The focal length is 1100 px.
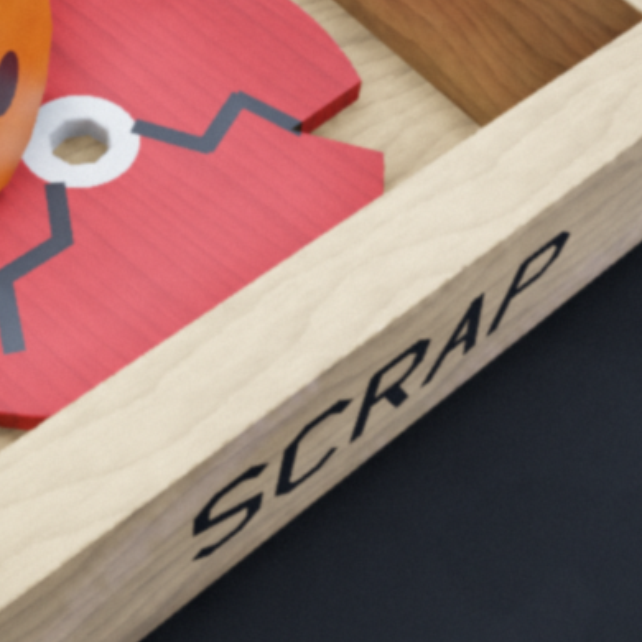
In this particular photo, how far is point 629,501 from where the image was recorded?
0.208 metres

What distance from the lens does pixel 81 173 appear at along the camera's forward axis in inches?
8.47

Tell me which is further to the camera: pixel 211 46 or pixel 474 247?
pixel 211 46

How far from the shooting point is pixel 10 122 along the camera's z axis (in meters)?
0.204

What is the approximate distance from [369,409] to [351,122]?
8.2 centimetres

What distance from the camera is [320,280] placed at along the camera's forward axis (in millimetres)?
155

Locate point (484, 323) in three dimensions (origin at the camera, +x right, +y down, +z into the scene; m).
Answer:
(0.029, 0.000, 0.193)

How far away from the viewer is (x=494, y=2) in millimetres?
218

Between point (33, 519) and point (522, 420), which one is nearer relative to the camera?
point (33, 519)

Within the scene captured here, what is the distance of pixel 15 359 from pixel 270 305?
0.062 m

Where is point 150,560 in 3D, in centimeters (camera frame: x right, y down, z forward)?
(-2.4, 3.4, 15.4)

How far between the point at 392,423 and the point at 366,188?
51 millimetres

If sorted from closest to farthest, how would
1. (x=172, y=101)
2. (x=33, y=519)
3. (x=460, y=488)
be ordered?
(x=33, y=519)
(x=460, y=488)
(x=172, y=101)

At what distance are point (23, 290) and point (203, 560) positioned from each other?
0.203ft

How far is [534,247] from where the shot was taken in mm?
179

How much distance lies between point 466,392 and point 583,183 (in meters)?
0.058

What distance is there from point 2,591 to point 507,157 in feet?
0.322

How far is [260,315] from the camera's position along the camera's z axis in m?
0.151

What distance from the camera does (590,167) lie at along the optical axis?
0.172 meters

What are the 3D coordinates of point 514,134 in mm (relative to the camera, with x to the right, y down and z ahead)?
(30, -29, 174)

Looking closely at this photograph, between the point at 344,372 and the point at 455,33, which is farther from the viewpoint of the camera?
the point at 455,33

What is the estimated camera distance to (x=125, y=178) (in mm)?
216

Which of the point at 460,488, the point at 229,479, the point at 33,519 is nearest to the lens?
the point at 33,519
